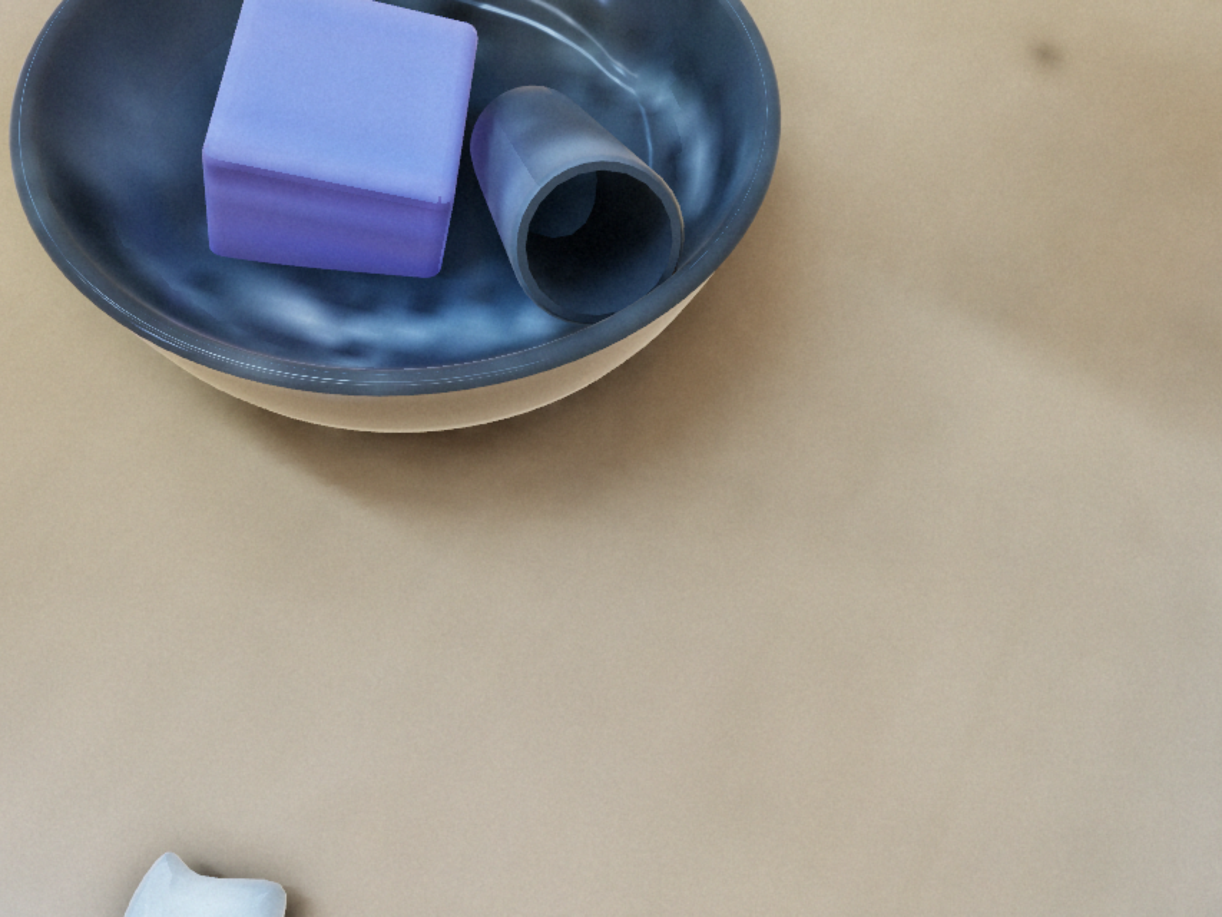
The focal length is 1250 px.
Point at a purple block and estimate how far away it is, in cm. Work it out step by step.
Position in the image: (313, 89)
Endpoints: (212, 115), (461, 152)
Span in the image = √((461 − 212)² + (152 − 115)²) = 252 px
True span ≈ 2.8 cm
Distance = focal length × true span / span in the image = 1250 × 2.8 / 252 = 13.9 cm
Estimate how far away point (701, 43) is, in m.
0.17
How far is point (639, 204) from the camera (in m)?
0.15
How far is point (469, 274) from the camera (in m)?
0.16
